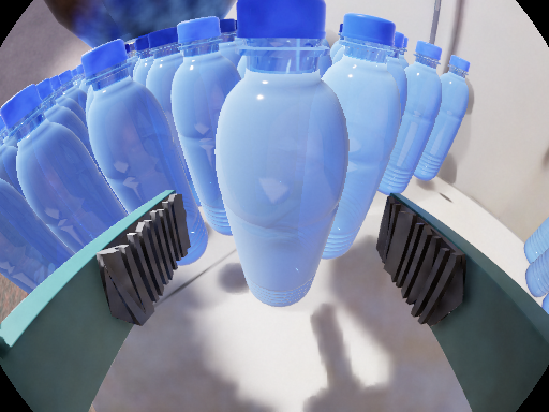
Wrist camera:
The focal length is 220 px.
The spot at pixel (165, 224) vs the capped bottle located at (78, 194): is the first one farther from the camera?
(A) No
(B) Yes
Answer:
(A)
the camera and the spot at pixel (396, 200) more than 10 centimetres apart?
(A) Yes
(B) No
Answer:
(B)
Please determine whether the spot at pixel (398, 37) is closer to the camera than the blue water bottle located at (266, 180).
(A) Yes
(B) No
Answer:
(B)
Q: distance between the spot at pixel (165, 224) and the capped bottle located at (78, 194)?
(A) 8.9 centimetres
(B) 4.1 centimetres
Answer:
(A)
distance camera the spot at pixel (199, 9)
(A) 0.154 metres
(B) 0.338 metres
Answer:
(A)
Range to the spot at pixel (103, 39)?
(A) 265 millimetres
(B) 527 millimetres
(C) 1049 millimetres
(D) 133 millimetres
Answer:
(D)
